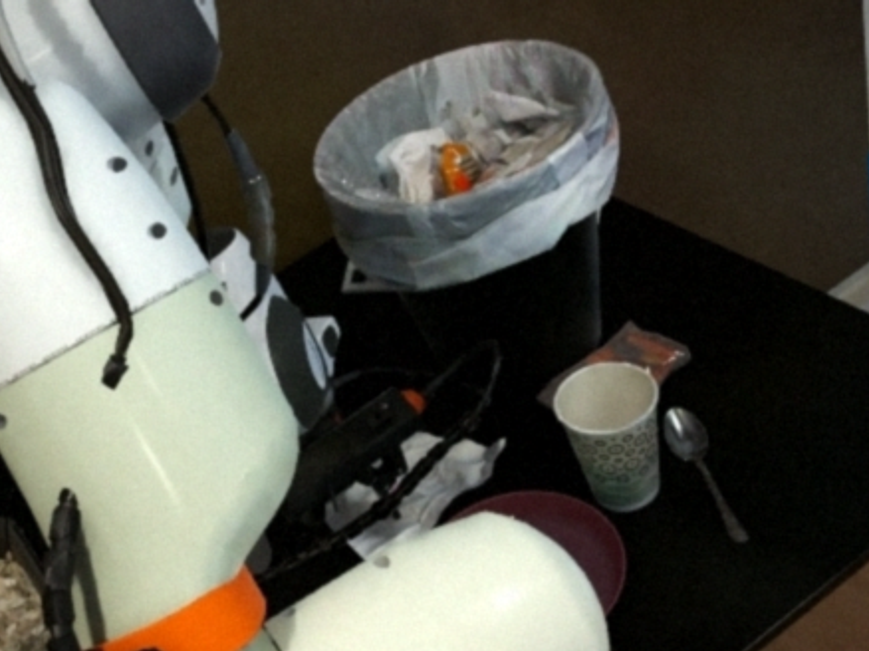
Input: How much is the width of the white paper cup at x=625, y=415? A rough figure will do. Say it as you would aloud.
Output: three inches
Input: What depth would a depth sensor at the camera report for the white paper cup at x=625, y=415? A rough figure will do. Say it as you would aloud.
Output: forty-five inches
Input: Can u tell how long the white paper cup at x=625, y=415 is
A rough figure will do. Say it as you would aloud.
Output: five inches
